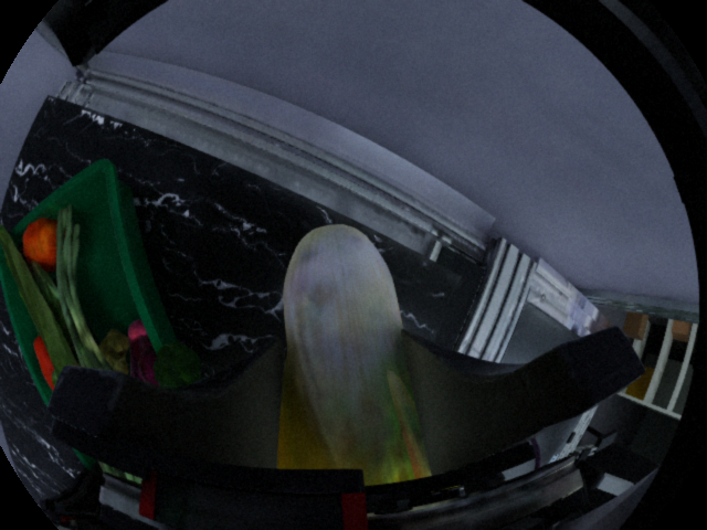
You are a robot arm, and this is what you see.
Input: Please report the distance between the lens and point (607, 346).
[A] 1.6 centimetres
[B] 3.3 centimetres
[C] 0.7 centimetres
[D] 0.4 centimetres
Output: B
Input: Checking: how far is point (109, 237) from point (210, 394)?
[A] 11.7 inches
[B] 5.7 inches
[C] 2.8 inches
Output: A
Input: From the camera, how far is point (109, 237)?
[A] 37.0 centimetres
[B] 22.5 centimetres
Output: B
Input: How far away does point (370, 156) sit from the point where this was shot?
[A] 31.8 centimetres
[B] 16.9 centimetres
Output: A
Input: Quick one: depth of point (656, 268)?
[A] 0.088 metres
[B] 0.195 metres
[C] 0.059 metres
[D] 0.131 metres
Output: B
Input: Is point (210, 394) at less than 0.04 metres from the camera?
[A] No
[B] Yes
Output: A
